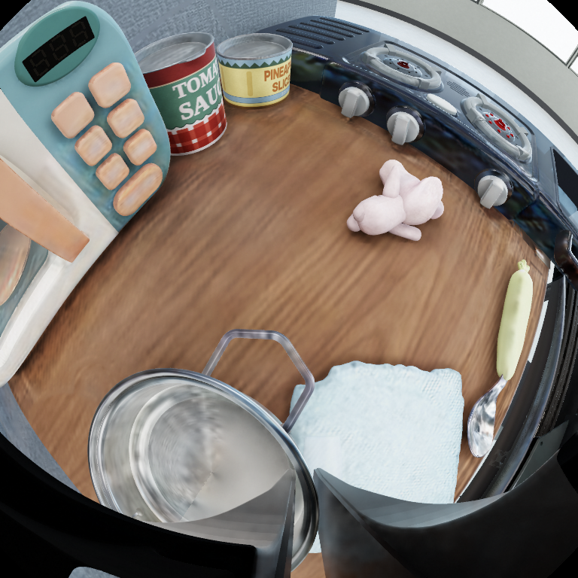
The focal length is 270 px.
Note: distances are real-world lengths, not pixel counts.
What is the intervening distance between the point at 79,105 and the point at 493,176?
0.274 meters

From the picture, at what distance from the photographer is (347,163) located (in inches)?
7.36

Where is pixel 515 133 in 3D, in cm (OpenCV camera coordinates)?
(23.1, -15.9, 16.9)

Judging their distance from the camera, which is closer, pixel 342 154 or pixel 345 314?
pixel 345 314

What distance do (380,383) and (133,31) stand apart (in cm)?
33.1

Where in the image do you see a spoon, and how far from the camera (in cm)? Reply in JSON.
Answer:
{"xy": [506, 358], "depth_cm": 13.0}

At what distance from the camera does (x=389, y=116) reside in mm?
185

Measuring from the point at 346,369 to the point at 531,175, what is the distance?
23.7 centimetres

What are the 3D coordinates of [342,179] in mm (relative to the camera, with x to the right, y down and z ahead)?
(39, -80, 182)

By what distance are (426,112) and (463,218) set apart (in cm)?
9.3

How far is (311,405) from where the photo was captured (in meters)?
0.129

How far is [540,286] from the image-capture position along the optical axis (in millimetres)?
165

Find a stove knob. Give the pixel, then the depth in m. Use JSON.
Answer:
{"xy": [492, 193], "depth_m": 0.164}

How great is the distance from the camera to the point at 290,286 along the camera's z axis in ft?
0.511

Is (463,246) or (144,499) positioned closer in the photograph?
(144,499)

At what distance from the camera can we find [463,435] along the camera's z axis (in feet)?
0.427

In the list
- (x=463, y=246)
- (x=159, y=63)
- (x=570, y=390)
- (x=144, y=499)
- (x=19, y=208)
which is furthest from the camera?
(x=570, y=390)

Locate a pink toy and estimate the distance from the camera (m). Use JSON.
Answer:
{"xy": [396, 207], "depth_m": 0.151}

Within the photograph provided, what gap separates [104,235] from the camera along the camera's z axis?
0.464 feet

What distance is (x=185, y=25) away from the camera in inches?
6.17
